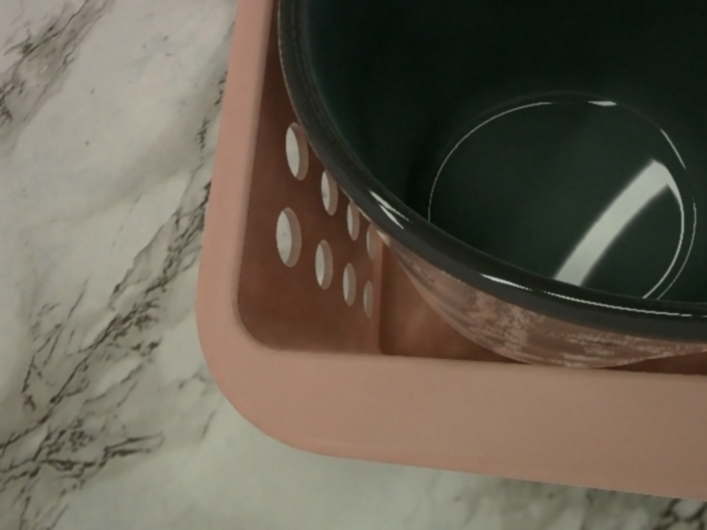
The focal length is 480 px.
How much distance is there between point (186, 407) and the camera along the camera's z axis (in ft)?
0.485

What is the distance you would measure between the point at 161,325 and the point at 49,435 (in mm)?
51

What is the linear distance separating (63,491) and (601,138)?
0.192 metres

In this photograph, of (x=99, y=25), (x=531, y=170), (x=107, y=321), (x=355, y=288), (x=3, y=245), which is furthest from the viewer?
(x=99, y=25)

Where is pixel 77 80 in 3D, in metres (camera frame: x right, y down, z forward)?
(-0.115, -0.077, 0.200)

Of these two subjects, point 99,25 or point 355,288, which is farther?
point 99,25

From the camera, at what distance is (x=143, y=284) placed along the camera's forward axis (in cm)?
16.4

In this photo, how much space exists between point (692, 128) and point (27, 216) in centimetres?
22.2

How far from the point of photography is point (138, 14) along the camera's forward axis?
20.2cm

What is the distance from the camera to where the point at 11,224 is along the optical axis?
0.611ft

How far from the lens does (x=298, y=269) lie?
0.256 feet

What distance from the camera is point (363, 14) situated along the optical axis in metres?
0.084

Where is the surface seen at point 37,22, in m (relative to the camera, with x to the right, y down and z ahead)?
(-0.143, -0.110, 0.216)

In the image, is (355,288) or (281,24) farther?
(355,288)

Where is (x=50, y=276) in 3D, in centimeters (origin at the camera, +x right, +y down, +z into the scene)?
(-11.1, 0.4, 17.5)

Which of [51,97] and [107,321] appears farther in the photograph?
[51,97]

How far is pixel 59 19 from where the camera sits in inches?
8.39

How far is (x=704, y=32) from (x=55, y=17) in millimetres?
244

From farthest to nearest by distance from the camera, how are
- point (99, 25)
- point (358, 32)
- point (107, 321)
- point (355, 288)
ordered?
1. point (99, 25)
2. point (107, 321)
3. point (355, 288)
4. point (358, 32)

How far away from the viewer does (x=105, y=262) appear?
17.0 centimetres

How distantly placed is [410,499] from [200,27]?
186mm

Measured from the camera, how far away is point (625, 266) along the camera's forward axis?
0.396ft
